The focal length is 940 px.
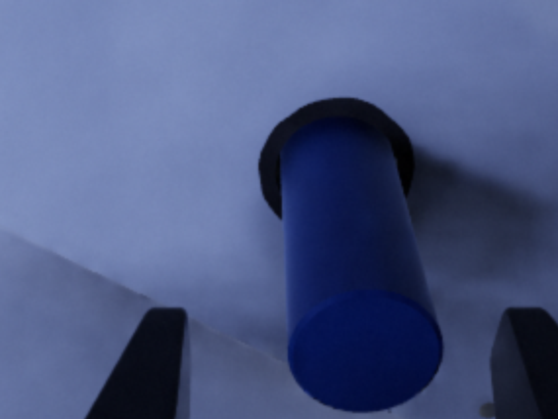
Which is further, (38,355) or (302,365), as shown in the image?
(38,355)

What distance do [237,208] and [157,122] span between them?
0.017m

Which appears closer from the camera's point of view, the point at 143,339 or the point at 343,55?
the point at 143,339

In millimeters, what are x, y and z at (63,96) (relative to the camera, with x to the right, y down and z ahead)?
(-29, -15, 126)

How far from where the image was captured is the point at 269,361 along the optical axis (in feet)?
0.526

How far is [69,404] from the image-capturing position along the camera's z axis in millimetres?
164

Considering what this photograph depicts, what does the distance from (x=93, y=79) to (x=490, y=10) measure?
53 mm

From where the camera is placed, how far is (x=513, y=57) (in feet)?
0.408

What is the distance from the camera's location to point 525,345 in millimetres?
94

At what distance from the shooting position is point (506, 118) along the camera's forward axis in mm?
129

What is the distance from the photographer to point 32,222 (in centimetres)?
13.6

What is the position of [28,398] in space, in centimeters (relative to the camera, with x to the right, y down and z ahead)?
(-4.3, 3.3, 16.3)

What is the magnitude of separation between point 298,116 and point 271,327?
0.036 metres

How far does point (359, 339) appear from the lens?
0.096 metres

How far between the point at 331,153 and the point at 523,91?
28mm

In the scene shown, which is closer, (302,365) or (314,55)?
(302,365)

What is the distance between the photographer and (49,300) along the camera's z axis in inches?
6.03
